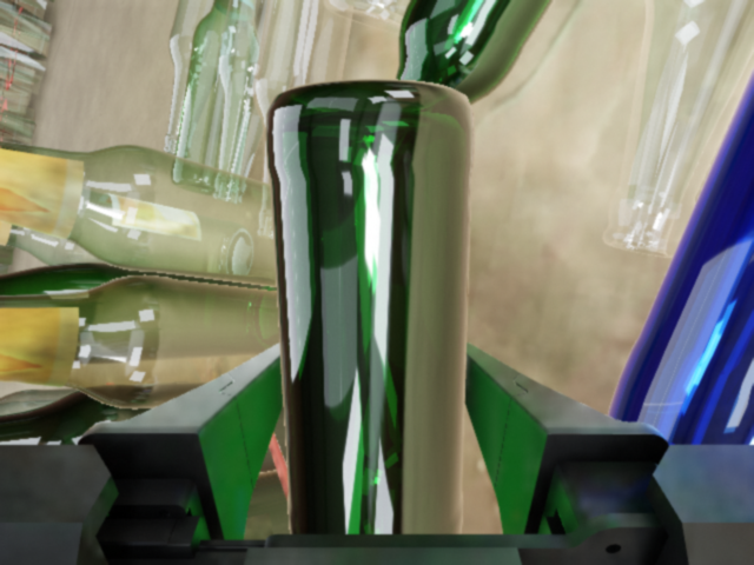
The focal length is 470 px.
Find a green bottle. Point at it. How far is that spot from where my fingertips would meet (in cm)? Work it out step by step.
Where the fingertips would meet: pixel (379, 350), depth ≈ 18.1 cm
Green bottle: pixel (388, 296), depth ≈ 12.7 cm
Ahead = object depth - fingertip depth = 12.7 - 18.1 = -5.4 cm
Right of the fingertips ≈ 0.2 cm
Down from the fingertips ≈ -2.2 cm
Straight-line distance = sqrt(ahead^2 + right^2 + down^2) = sqrt((-5.4)^2 + 0.2^2 + (-2.2)^2) = 5.8 cm
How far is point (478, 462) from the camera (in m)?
0.256
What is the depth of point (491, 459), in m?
0.144
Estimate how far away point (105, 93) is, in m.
0.942
